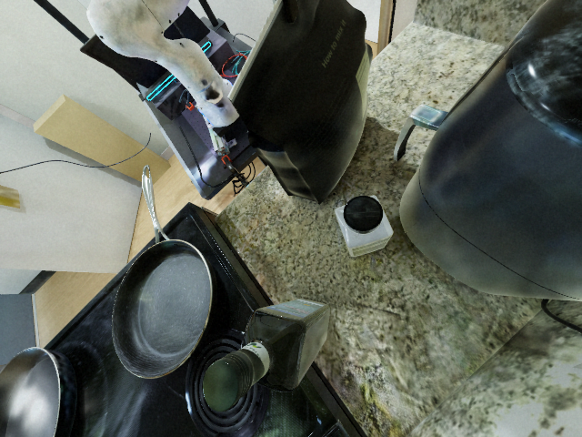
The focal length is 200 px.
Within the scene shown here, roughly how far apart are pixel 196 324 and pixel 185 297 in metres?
0.068

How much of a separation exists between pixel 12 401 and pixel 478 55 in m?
1.476

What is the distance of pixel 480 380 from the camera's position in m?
0.304

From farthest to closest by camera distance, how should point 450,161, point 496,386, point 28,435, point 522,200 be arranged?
1. point 28,435
2. point 496,386
3. point 450,161
4. point 522,200

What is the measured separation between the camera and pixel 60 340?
0.562 metres

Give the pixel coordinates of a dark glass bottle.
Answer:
(295, 327)

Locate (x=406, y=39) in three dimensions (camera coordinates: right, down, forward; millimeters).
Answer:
(322, -496, 558)

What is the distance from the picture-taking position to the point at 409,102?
50.0 cm

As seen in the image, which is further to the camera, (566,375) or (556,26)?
(566,375)

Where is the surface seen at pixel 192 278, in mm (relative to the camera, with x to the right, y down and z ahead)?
(-232, 140, 472)

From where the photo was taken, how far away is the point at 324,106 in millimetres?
323

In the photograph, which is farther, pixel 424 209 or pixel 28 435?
pixel 28 435

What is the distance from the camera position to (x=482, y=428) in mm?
246

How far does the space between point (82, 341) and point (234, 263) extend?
48.6 cm

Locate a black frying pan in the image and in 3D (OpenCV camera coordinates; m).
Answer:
[179, 309], at (-0.253, 0.208, 0.457)

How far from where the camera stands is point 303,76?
0.295 meters

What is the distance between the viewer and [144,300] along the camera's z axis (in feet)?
1.631

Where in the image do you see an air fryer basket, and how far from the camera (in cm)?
(425,117), 30.7 cm

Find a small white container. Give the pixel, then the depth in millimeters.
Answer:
(360, 237), 315 millimeters

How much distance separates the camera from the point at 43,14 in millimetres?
1188

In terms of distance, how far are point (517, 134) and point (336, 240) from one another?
0.336 m
